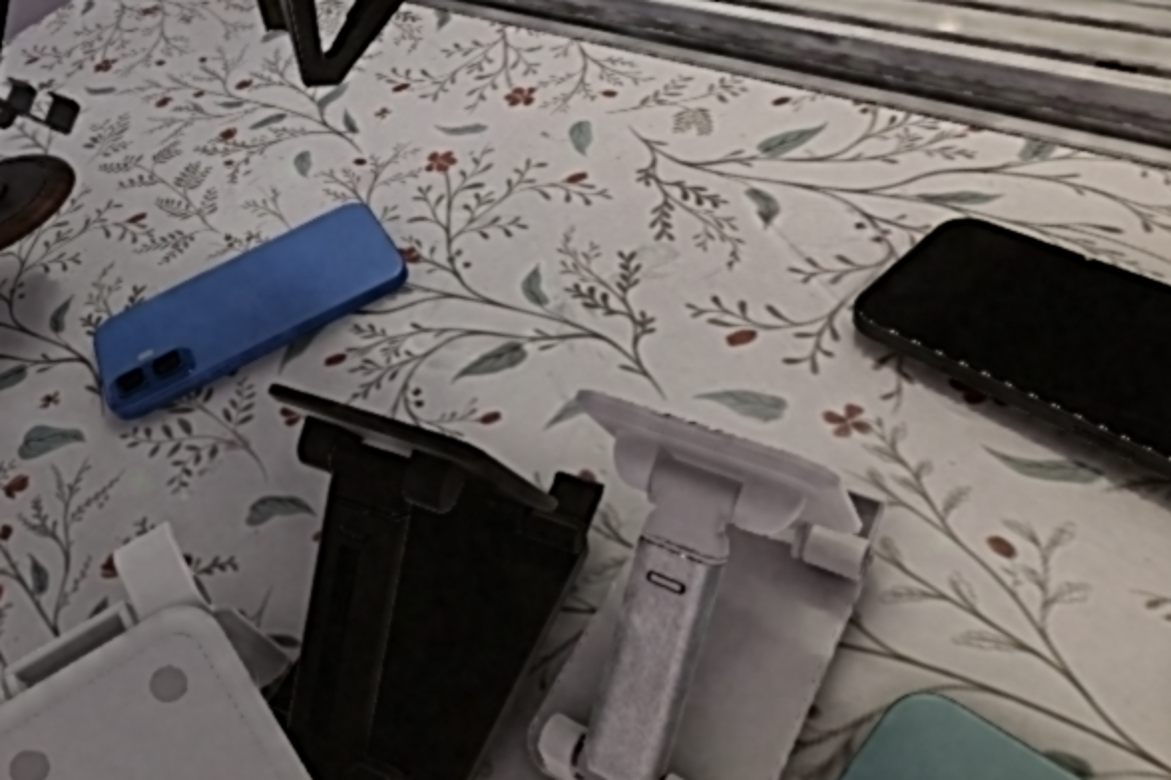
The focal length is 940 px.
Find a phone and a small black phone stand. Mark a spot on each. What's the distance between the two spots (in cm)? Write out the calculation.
Phone: at (194, 339), depth ≈ 43.2 cm
Small black phone stand: at (409, 617), depth ≈ 30.7 cm
Difference across the image ≈ 14.3 cm
Depth difference = 43.2 − 30.7 = 12.5 cm
Distance = √(difference across the image² + depth difference²) = √(14.3² + 12.5²) = 19.0 cm
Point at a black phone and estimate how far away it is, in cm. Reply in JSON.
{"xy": [1018, 291], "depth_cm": 33.1}
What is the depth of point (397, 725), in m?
0.284
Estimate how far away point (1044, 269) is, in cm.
33.5
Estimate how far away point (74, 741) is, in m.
0.217
